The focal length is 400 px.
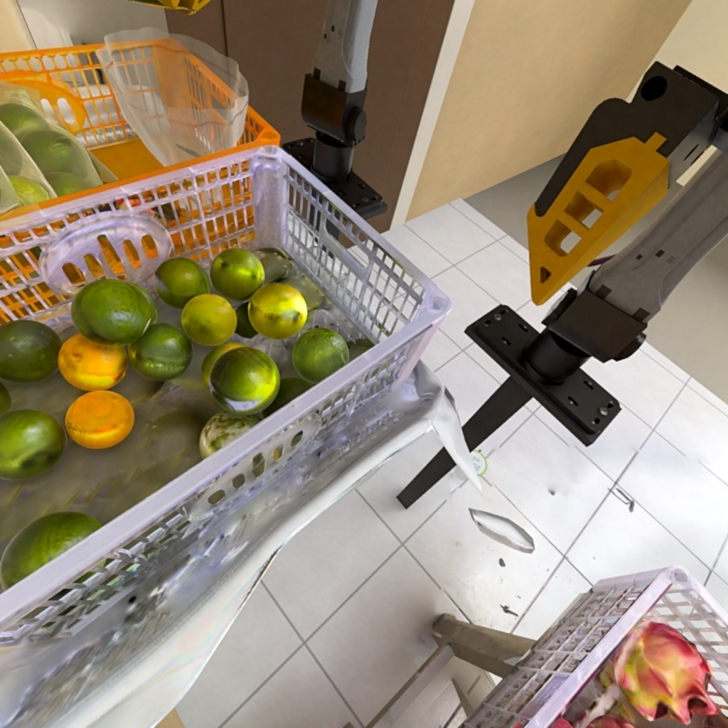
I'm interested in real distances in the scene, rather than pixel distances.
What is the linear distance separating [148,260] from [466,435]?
0.548m

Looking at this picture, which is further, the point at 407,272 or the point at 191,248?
the point at 191,248

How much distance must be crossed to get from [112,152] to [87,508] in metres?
0.536

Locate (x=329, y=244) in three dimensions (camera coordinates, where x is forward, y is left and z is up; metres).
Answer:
(0.459, 0.040, 0.138)

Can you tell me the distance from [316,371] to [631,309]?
1.012ft

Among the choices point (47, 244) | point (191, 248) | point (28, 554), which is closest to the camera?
point (28, 554)

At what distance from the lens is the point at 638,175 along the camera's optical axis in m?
0.117

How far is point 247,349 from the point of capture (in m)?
0.338

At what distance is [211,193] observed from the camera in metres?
0.465

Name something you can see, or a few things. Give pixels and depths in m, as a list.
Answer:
- small orange citrus fruit (86, 421): 0.333 m
- green lime (234, 273): 0.437 m
- translucent plastic bag (196, 112): 0.404 m
- dragon fruit (653, 678): 0.452 m

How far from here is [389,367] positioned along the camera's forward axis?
1.229ft

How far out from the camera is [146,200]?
420 millimetres

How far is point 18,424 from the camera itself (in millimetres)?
316

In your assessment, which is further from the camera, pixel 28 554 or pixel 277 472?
pixel 277 472

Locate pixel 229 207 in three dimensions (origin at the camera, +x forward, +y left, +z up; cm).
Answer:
(47.3, 16.0, 18.6)

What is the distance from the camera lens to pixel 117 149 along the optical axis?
608mm

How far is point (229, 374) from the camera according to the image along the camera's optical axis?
12.59 inches

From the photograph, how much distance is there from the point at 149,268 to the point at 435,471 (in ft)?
2.143
